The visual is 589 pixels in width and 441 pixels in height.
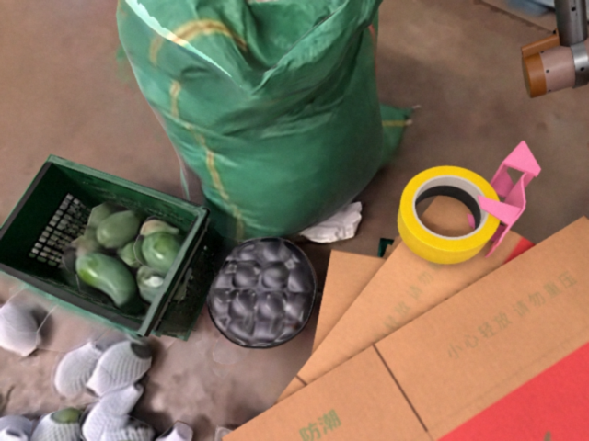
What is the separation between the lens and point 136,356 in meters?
1.081

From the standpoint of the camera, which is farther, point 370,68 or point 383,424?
point 370,68

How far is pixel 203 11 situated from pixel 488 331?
0.565 metres

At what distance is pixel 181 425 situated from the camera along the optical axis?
106.5cm

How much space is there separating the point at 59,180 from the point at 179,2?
2.782ft

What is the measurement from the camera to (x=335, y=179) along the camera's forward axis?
3.216ft

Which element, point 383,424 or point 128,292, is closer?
point 383,424

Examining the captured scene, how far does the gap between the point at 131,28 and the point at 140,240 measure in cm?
60.4

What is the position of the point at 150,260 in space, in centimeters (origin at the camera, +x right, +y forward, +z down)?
(-40.8, 108.8, 11.4)

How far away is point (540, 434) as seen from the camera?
14.92 inches

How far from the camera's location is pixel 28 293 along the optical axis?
120.1 cm

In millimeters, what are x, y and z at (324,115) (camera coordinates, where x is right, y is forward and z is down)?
(65, 833, -229)

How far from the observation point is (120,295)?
41.96 inches

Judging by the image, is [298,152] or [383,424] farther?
[298,152]

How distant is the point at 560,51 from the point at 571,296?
280 mm

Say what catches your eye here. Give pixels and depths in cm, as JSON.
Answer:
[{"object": "green plastic crate", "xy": [40, 212], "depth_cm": 115.0}, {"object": "black round stool", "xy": [271, 273], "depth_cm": 104.6}, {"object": "pink tape dispenser", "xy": [513, 204], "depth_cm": 44.6}]

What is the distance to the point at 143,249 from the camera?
1.108 m

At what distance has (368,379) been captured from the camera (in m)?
0.415
